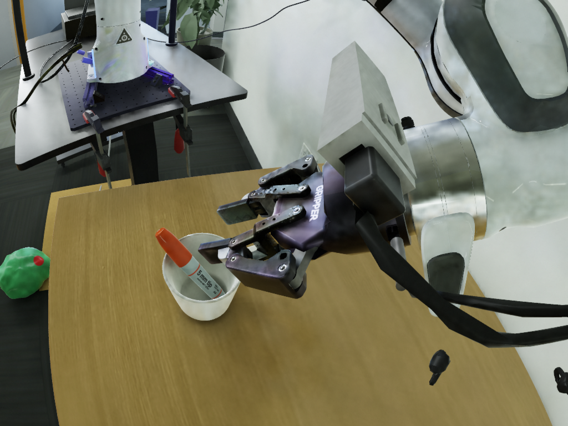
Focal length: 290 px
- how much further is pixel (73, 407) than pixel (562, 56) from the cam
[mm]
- 146mm.
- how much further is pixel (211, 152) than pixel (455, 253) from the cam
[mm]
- 1591mm.
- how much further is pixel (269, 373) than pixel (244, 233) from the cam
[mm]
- 108mm.
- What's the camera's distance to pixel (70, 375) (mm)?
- 261mm.
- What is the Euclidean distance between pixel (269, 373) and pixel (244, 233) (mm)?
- 219mm.
